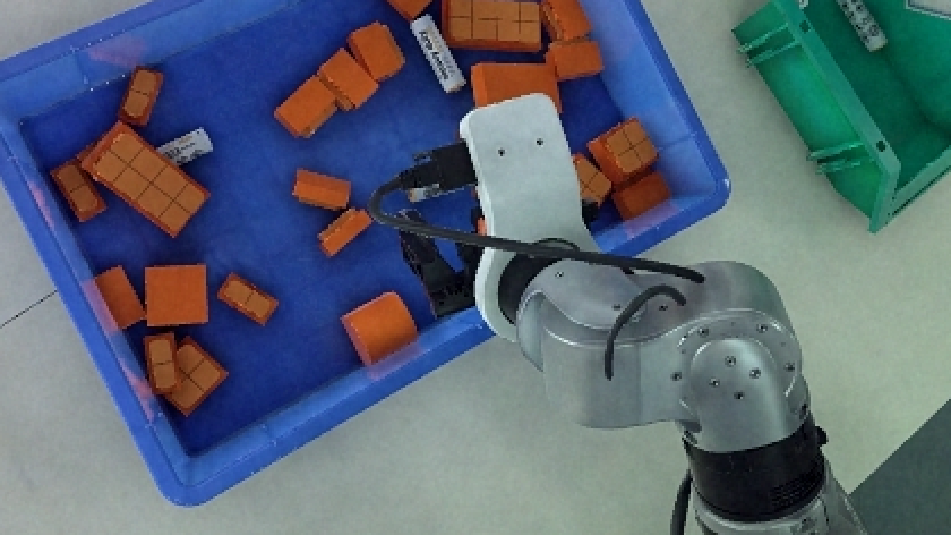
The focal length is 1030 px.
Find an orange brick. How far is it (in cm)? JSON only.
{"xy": [311, 109], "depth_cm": 61.1}
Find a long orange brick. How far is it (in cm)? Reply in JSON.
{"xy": [503, 28], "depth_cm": 65.6}
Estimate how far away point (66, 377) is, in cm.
57.3
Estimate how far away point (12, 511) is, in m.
0.556
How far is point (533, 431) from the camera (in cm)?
64.4
